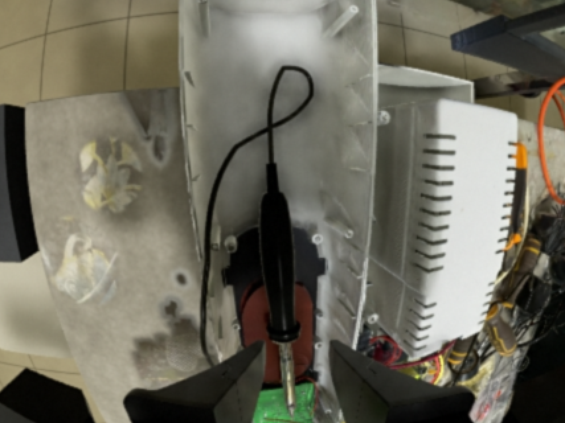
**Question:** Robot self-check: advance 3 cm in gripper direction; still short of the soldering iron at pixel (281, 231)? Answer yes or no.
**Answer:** Yes

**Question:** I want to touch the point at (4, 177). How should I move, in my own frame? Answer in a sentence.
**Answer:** For the jaws to reach the point at (4, 177), they need to travel 24.9 cm to the left, 8.2 cm up and 5.2 cm forward.

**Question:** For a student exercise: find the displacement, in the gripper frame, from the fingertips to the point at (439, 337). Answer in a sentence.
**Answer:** Seen from the gripper's frame, the fingertips reach the point at (439, 337) by moving 9.1 cm to the right, 2.0 cm down and 2.3 cm forward.

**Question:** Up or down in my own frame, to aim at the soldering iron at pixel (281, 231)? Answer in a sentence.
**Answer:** In the camera picture, the jaws need to travel toward the soldering iron at pixel (281, 231) by going up.

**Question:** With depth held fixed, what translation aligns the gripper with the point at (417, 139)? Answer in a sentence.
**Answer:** The in-plane displacement between the gripper axis and the point at (417, 139) amounts to 6.3 cm to the right and 10.1 cm up.

